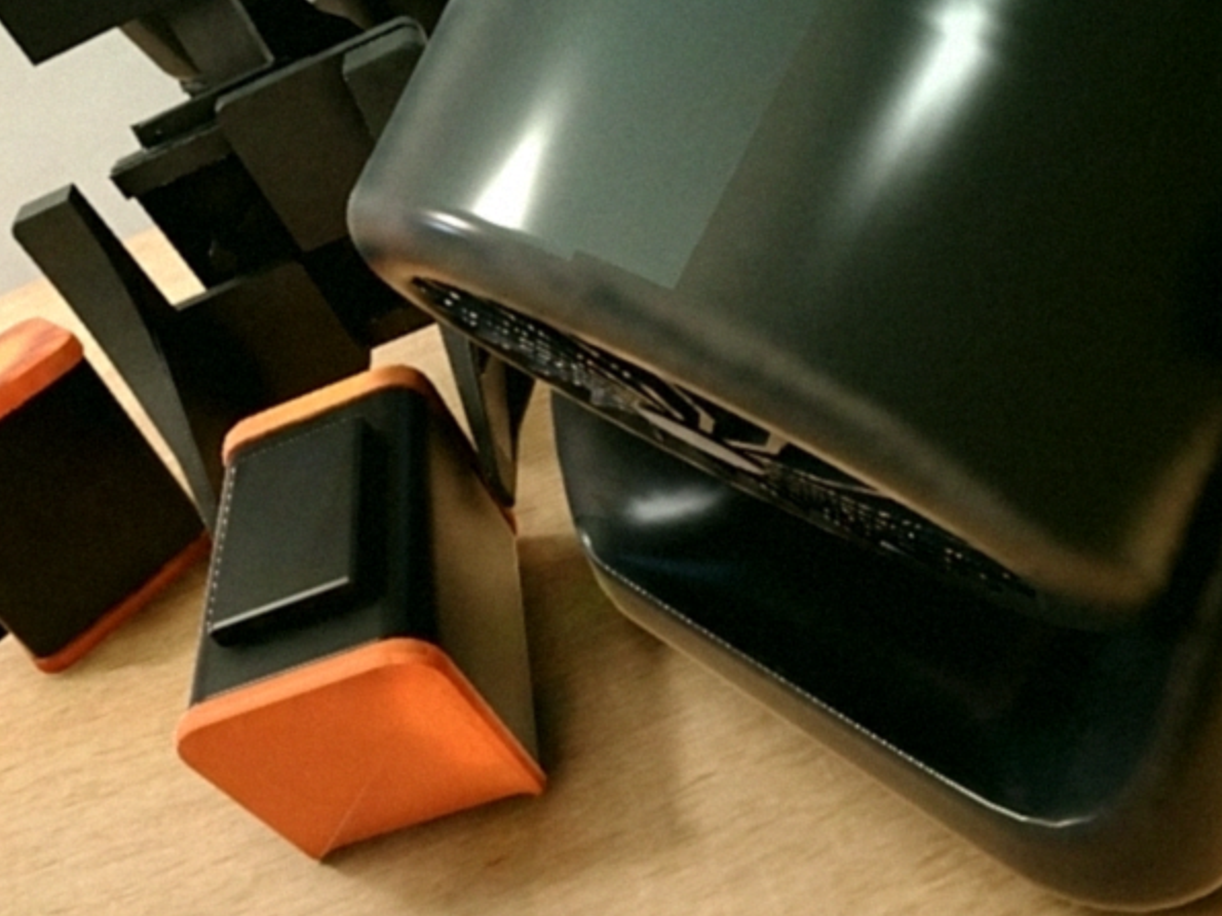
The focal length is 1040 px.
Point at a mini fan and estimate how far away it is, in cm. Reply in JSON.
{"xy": [354, 514], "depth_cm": 22.1}
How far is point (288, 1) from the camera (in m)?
0.38
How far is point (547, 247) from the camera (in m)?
0.12
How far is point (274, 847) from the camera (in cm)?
25.3
